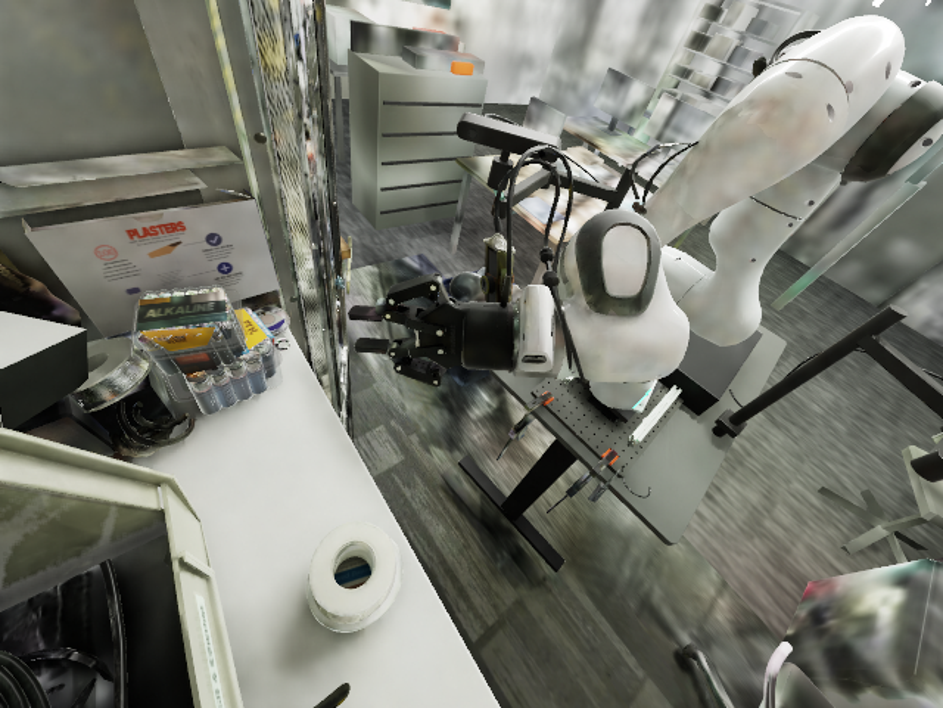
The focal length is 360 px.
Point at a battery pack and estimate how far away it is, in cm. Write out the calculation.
Position in the image: (202, 342)
Edges: (182, 289), (190, 372)
Size in pixels = √((190 − 182)² + (372 − 289)²) = 83 px
Real size ≈ 7.1 cm
Distance = focal length × real size ÷ size in pixels = 360 × 7.1 ÷ 83 = 30.8 cm
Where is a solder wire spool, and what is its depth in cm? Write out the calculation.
Position in the image: (324, 589)
Edges: (309, 572), (393, 572)
Size in pixels = 393 − 309 = 84 px
Real size ≈ 5.2 cm
Distance = focal length × real size ÷ size in pixels = 360 × 5.2 ÷ 84 = 22.3 cm
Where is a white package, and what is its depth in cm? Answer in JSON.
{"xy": [235, 257], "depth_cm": 34.7}
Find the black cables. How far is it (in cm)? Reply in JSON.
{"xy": [121, 691], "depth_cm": 17.0}
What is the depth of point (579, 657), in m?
1.416
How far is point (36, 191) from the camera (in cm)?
25.8
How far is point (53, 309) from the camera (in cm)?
29.5
